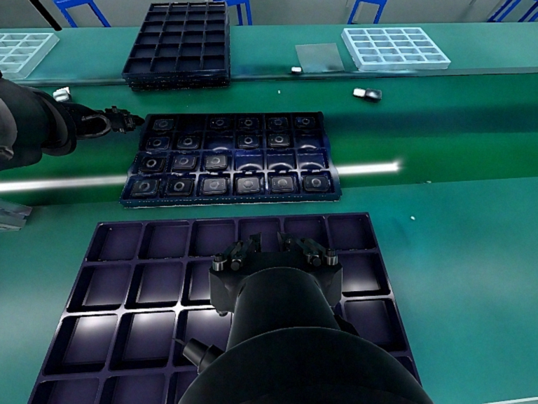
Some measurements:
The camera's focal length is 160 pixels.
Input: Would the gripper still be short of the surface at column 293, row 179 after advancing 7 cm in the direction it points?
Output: Yes.
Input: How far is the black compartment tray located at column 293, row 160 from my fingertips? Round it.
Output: 22 cm.
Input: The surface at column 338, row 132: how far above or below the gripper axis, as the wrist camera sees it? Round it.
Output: 21 cm up.
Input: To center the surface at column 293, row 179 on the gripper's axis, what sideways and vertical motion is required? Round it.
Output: 6 cm right, 8 cm up.
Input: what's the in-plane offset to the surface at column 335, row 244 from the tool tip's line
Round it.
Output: 11 cm right, 3 cm down.
